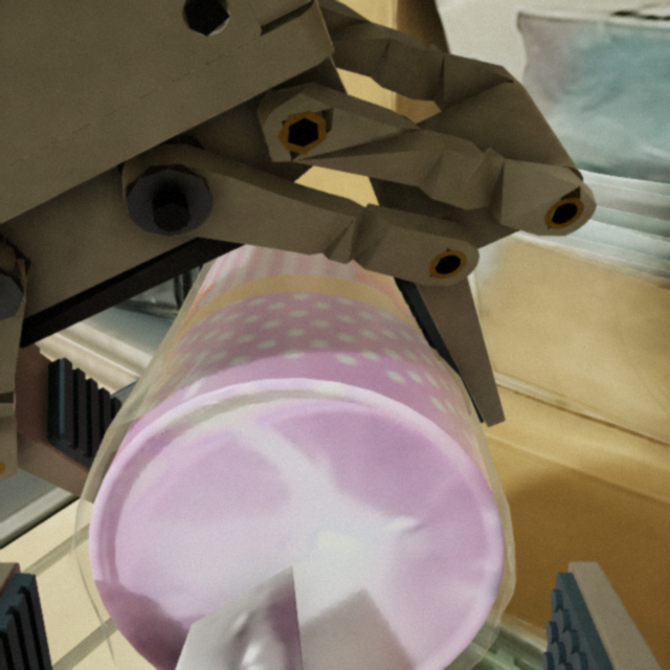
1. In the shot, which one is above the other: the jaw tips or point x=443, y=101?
Point x=443, y=101
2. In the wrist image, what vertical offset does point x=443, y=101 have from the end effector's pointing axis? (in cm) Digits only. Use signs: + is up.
+7.3
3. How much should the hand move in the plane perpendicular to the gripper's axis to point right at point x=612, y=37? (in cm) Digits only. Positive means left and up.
(-13.4, +7.8)
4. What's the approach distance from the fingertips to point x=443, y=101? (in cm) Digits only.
2.6
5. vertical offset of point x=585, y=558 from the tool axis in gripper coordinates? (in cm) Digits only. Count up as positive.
-16.8
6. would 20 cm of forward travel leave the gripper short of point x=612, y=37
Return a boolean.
True
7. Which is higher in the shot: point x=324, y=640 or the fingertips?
The fingertips
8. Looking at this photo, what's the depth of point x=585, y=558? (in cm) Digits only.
39.1
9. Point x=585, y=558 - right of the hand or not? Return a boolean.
True
